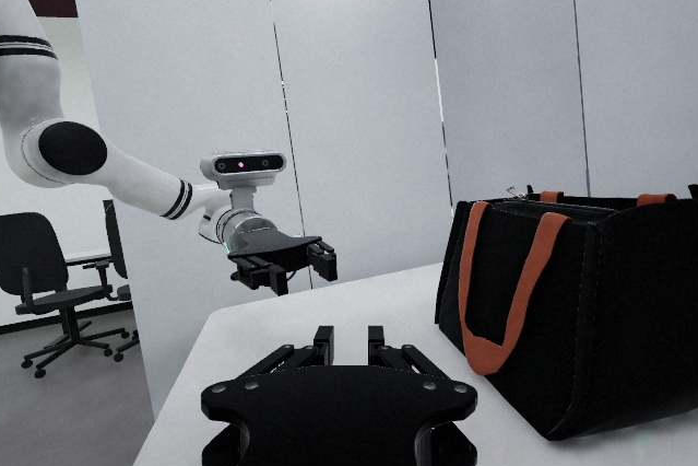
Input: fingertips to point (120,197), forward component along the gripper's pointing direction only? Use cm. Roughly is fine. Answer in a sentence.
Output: The forward offset of point (120,197) from the gripper's fingertips along the gripper's pointing direction is 23 cm.
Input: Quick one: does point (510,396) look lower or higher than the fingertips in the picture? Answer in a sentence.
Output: Point (510,396) is lower in the picture.
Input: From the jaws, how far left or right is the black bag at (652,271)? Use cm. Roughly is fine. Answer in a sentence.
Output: To line the gripper up with the black bag at (652,271), it needs to move 23 cm right.
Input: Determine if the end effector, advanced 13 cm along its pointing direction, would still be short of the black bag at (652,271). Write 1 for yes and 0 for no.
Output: 0
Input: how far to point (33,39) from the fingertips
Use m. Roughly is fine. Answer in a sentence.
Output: Measured at the fingertips, my distance to point (33,39) is 0.44 m.
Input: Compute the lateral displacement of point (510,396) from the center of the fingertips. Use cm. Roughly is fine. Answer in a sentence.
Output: Laterally, point (510,396) lies away from the gripper tips by 14 cm right.
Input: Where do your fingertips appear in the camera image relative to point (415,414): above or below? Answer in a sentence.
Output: The fingertips appear above point (415,414) in the camera image.
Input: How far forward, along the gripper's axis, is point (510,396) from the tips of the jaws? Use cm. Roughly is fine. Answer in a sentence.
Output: Moving straight along its axis, the tool tip reaches the level of point (510,396) after 11 cm.
